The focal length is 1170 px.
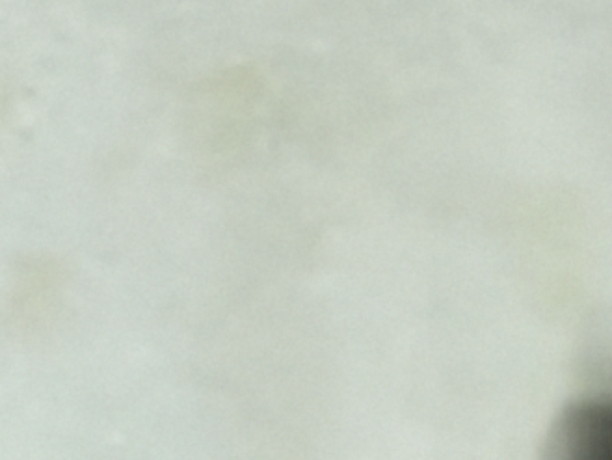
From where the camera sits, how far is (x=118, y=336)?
20.5cm

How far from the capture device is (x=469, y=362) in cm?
20.1

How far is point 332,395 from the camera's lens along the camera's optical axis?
7.88 inches

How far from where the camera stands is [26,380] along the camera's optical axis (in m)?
0.204

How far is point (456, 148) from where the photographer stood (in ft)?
0.699

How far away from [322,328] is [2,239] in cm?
6.0

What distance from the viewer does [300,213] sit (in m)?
0.211

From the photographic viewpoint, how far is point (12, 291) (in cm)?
20.9

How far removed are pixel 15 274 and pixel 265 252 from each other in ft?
0.146

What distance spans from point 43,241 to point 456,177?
7.5 cm

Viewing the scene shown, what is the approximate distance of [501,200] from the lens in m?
0.209

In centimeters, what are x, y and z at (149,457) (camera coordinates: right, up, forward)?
(-2.6, -3.8, 19.9)

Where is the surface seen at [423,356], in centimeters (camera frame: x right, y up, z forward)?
(2.0, -2.2, 20.1)

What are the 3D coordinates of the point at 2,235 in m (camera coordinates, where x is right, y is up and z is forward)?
(-0.054, -0.001, 0.212)

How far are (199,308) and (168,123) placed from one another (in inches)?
1.41

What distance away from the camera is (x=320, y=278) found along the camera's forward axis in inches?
8.14
